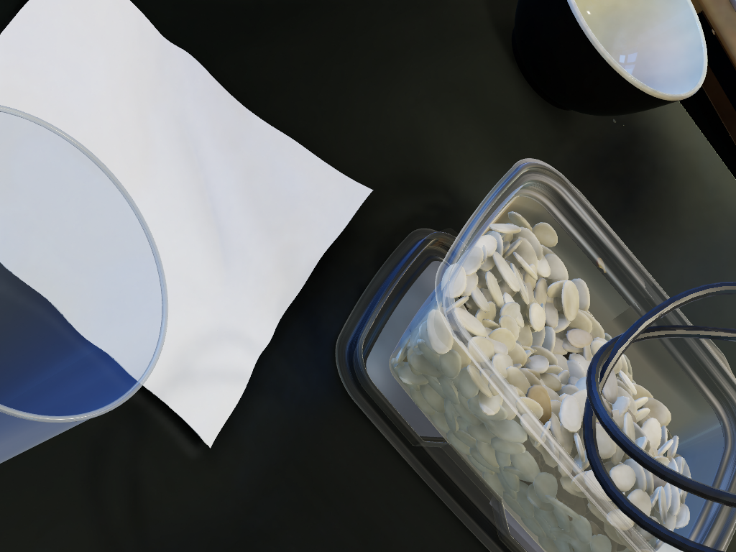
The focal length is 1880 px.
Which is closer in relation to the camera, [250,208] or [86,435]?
[86,435]

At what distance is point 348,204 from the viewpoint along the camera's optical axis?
2.800ft

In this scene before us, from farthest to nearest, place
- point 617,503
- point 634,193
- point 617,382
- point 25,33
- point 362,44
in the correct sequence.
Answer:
1. point 634,193
2. point 362,44
3. point 617,382
4. point 25,33
5. point 617,503

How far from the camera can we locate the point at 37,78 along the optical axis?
2.544ft

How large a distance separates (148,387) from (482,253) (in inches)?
7.02

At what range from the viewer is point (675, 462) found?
0.887 m

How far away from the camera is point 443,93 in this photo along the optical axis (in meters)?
0.969

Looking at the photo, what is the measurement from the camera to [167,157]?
2.661ft

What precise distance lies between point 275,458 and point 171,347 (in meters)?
0.065

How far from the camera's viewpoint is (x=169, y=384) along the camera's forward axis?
75.0cm

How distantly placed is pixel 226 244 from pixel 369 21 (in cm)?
19.4

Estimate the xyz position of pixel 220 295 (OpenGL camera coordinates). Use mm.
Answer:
(-62, -8, -796)

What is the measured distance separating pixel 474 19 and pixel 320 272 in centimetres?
23.3

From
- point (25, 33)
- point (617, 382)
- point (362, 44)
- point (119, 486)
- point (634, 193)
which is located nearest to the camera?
point (119, 486)

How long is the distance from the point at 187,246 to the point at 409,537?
15.7 cm

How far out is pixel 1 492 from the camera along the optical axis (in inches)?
26.80

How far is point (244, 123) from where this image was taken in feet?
2.783

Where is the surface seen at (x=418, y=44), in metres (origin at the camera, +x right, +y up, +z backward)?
(0.026, 0.119, -0.973)

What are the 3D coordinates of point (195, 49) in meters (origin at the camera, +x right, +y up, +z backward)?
(-0.078, 0.103, -0.856)

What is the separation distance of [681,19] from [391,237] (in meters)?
0.259

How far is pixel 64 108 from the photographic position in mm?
778

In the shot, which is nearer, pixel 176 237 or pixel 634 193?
pixel 176 237

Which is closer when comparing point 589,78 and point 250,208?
point 250,208
